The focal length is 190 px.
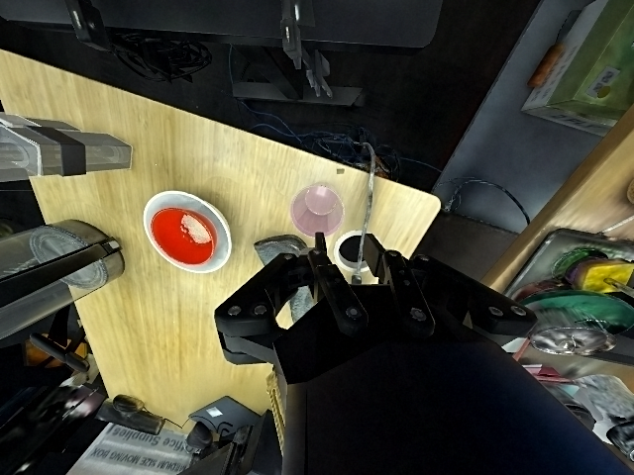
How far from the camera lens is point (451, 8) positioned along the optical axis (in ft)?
2.475

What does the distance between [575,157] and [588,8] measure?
1.786ft

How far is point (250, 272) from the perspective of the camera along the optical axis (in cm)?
41.7

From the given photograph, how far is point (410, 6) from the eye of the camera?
9.06 inches

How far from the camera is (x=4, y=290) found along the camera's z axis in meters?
0.246

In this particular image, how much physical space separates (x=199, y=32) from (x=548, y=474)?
1.408 ft

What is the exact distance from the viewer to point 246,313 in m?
0.076

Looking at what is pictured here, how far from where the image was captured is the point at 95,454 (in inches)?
30.20

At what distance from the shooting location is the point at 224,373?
23.41 inches

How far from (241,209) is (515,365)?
1.230ft

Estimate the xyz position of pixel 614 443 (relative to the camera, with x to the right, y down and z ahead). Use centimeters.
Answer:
(77.4, 53.7, 49.1)

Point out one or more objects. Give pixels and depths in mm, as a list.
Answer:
- baking tray [552,244]: 405 mm
- carton [578,121]: 770 mm
- purple cup [320,195]: 327 mm
- clear glass kettle [34,263]: 313 mm

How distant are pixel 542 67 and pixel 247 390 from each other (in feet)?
5.310

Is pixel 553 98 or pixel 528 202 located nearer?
pixel 553 98

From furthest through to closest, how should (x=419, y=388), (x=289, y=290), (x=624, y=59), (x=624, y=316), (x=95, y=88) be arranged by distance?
(x=624, y=59) > (x=624, y=316) > (x=95, y=88) > (x=289, y=290) > (x=419, y=388)

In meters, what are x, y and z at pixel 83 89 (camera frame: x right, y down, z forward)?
(-0.366, -0.233, 0.297)

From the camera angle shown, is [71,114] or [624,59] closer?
[71,114]

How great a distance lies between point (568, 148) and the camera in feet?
2.853
